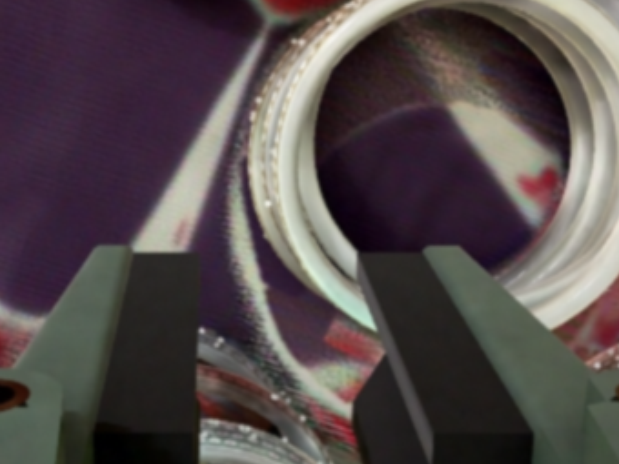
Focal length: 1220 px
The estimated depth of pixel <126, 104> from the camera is 0.23 m.
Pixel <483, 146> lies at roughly 0.23 m from the camera.
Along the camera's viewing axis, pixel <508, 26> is 0.22 m out.
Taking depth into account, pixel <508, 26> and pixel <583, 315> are 0.06 m apart.
